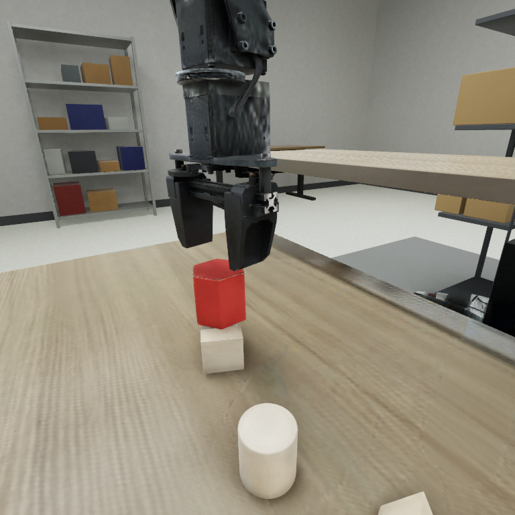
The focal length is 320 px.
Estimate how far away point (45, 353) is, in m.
0.26
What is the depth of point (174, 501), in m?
0.15
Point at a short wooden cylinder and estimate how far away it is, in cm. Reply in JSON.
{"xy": [263, 459], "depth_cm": 14.2}
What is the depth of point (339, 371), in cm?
23.3
